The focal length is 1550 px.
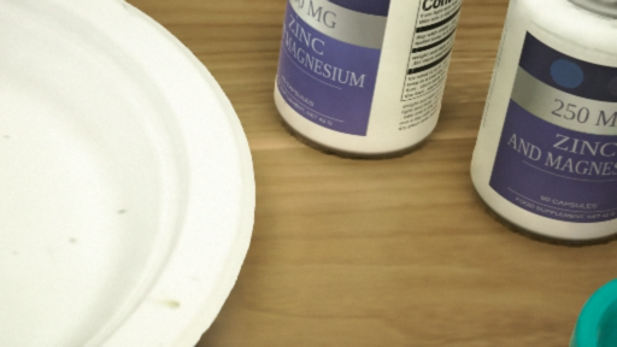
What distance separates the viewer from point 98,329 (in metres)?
0.35

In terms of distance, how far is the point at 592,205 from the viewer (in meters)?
0.39

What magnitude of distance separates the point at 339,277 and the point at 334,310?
0.01 m

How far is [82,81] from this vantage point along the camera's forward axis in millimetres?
412

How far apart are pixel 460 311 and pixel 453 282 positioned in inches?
0.41

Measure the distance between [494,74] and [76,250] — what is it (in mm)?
114

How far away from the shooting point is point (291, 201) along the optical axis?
40.0 centimetres

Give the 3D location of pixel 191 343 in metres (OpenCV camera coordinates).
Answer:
(-0.025, 0.036, 0.326)

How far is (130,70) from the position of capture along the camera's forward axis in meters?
0.41

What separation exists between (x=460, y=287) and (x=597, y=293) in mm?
84

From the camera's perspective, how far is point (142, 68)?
403mm

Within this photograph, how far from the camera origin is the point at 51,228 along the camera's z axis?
377 millimetres

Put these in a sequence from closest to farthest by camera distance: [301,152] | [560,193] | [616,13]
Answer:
[616,13]
[560,193]
[301,152]

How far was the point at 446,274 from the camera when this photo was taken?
0.39 metres

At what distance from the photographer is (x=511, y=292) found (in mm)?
382

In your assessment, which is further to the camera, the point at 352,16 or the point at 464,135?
the point at 464,135

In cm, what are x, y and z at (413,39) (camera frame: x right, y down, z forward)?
(2.7, -3.4, 39.5)

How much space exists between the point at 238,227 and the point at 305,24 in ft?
0.23

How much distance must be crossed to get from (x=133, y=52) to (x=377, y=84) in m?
0.07

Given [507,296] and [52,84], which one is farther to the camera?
[52,84]

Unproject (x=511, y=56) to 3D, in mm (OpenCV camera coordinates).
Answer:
(50, -29, 380)

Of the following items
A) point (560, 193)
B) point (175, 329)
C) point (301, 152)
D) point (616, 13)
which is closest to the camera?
point (175, 329)

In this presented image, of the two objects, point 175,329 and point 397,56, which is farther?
point 397,56
